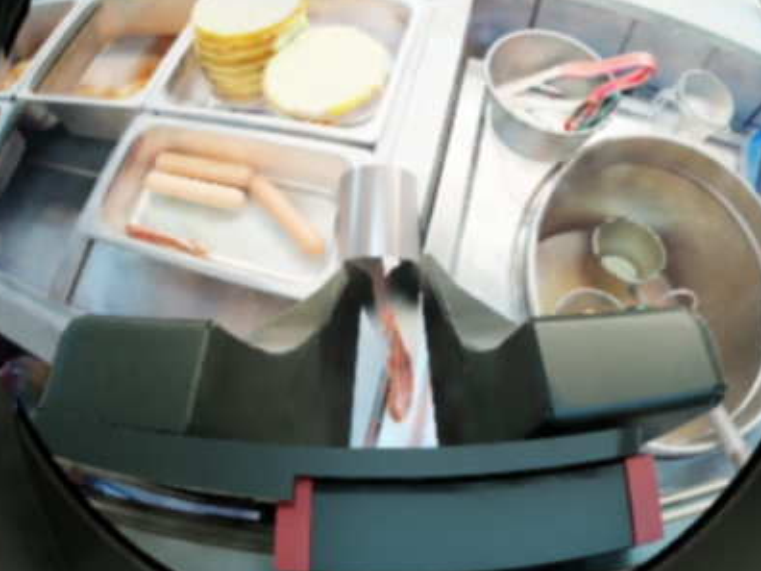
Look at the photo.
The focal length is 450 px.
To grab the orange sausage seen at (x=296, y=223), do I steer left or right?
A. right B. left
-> B
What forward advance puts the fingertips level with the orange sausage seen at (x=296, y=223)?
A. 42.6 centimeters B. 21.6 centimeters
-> B
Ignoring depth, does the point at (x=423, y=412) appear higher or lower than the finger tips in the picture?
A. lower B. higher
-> A
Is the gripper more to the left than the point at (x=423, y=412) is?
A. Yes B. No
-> A
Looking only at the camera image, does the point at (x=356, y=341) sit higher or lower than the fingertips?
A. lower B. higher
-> A
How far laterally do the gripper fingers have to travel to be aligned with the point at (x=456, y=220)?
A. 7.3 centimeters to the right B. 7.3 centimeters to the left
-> A
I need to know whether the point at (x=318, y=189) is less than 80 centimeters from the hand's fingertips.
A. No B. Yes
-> B
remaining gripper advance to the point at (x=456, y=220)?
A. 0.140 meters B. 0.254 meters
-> B
